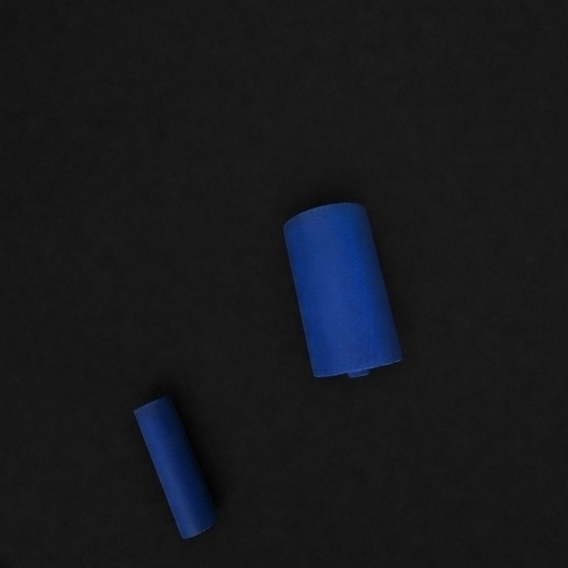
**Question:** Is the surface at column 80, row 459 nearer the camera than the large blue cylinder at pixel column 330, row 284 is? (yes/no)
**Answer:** No.

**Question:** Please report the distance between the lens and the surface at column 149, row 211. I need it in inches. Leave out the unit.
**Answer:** 7.0

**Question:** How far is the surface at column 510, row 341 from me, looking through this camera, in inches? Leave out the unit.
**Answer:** 6.4

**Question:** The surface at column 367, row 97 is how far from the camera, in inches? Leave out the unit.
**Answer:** 7.2

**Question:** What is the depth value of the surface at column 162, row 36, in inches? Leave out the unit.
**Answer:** 7.6

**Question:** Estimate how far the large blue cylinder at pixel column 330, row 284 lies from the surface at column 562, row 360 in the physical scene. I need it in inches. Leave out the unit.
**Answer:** 4.0

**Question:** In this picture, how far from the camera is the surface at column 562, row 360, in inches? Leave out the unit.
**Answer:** 6.3

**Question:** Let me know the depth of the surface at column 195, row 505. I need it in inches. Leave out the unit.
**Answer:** 5.7

